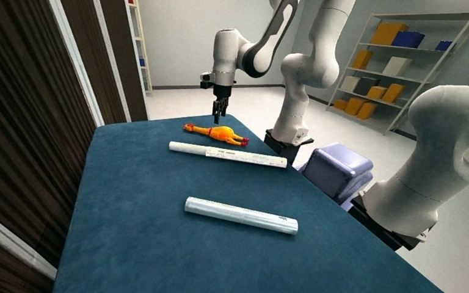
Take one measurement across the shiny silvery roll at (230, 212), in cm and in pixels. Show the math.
Physical size: about 30.2 cm
Edges: (185, 203), (298, 227)
Size in the image = sqrt((298 - 185)^2 + (227 - 203)^2) = 116 px
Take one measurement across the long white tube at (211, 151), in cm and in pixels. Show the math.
Physical size: about 47.9 cm
Edges: (169, 145), (286, 163)
Size in the image = sqrt((286 - 169)^2 + (163 - 145)^2) = 118 px
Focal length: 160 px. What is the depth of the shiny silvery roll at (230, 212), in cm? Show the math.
Depth = focal length * physical size / size in the image = 160 * 30.2 / 116 = 41.7 cm
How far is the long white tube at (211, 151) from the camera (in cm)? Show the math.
Depth = focal length * physical size / size in the image = 160 * 47.9 / 118 = 64.9 cm
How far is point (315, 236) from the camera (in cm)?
43.4
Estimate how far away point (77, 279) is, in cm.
30.4
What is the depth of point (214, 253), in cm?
36.9
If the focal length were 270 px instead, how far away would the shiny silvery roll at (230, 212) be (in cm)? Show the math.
Depth = focal length * physical size / size in the image = 270 * 30.2 / 116 = 70.3 cm
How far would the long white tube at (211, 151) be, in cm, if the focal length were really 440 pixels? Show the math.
Depth = focal length * physical size / size in the image = 440 * 47.9 / 118 = 178.6 cm
